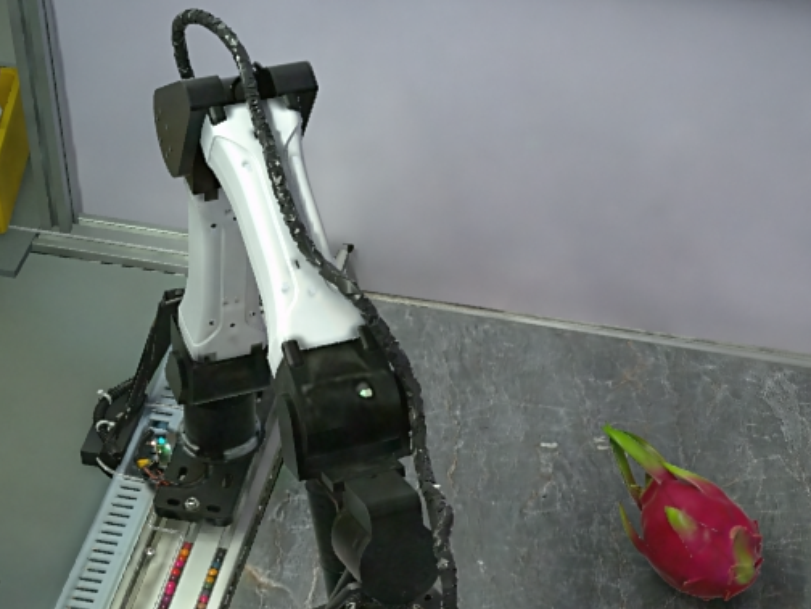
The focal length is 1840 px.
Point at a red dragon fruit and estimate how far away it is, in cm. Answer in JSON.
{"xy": [687, 540], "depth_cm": 151.0}
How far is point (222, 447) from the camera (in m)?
1.59
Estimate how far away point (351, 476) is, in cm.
119.1
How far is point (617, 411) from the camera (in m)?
1.71
